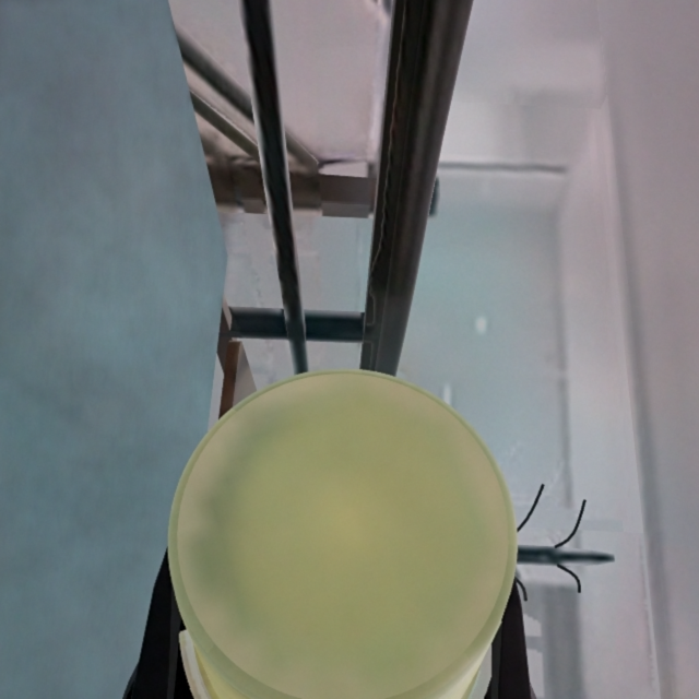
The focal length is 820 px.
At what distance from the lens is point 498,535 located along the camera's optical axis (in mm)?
109

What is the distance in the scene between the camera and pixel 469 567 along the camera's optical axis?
0.352ft

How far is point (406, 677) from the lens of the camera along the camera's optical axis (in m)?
0.101

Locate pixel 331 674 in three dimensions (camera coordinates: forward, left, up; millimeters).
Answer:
(101, 2, -40)

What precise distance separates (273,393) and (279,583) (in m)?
0.026

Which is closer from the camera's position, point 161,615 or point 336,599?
point 336,599

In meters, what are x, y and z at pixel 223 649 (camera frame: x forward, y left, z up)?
(0.101, 0.016, -0.037)

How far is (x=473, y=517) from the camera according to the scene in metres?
0.110

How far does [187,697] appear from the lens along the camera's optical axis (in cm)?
20.2

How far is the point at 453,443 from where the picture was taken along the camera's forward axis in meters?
0.115

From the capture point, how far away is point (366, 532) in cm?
10.9

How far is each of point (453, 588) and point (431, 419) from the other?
0.023 metres

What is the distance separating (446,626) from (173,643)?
76 millimetres

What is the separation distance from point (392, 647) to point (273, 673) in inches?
0.60

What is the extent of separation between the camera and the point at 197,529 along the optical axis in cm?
10.9

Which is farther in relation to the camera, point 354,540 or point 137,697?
point 137,697

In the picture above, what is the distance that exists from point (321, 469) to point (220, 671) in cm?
2.9

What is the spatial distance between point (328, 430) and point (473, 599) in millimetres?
30

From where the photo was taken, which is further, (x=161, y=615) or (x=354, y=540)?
(x=161, y=615)

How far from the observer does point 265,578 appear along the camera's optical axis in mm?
106

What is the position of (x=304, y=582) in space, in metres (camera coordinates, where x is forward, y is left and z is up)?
(0.106, 0.006, -0.030)
